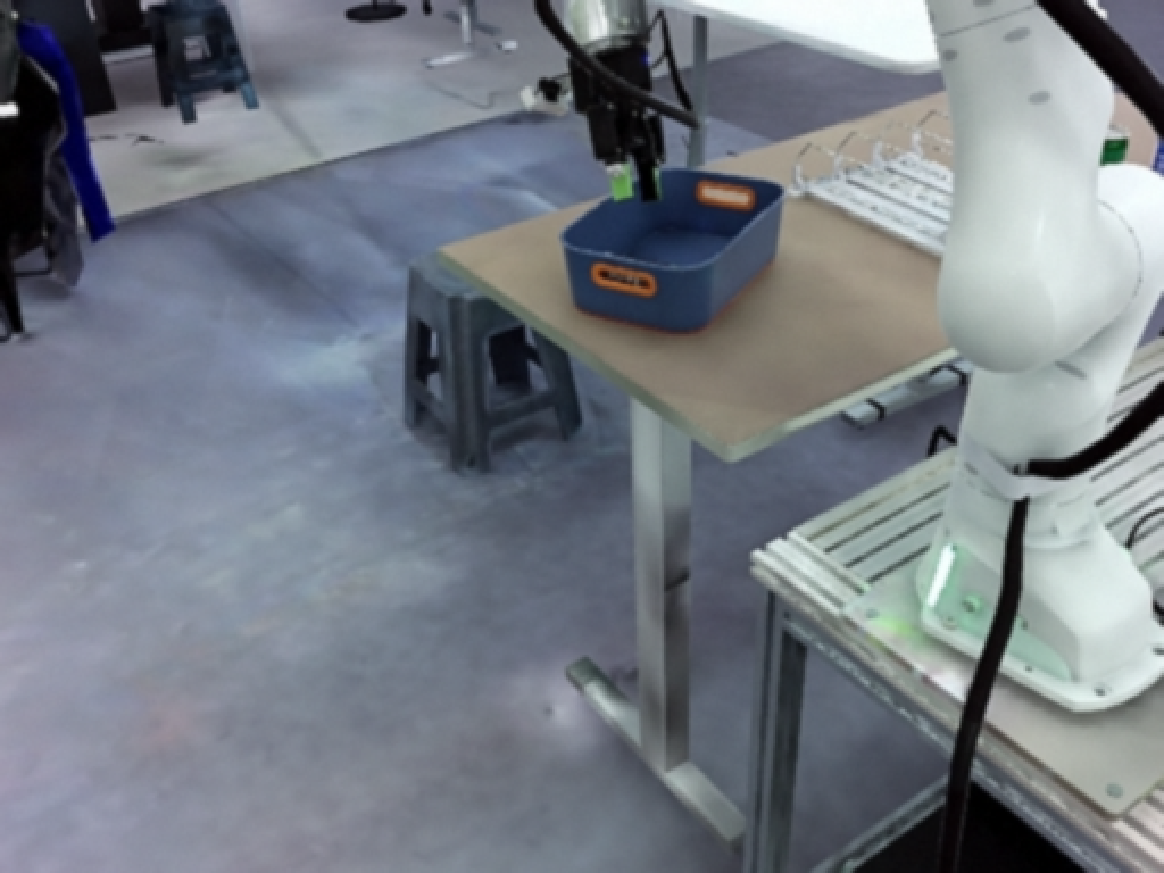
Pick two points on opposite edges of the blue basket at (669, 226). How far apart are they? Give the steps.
True span ≈ 26.6 cm
Edge pixels: (561, 233), (770, 264)
Apparent span = sqrt((770 - 561)^2 + (264 - 233)^2) = 211 px
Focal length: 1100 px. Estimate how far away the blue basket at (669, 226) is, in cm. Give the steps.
Distance from the camera = focal length * true span / apparent span = 1100 * 26.6 / 211 = 138.7 cm
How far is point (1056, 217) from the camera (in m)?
0.752
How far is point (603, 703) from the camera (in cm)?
188.5
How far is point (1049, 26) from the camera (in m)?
0.746
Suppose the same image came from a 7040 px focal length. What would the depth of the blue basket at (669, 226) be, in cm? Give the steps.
Distance from the camera = focal length * true span / apparent span = 7040 * 26.6 / 211 = 887.5 cm
